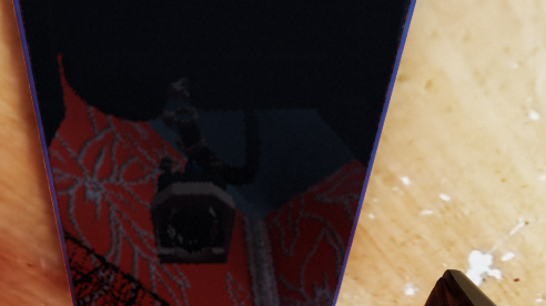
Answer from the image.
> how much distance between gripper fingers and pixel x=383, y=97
0.053 metres.
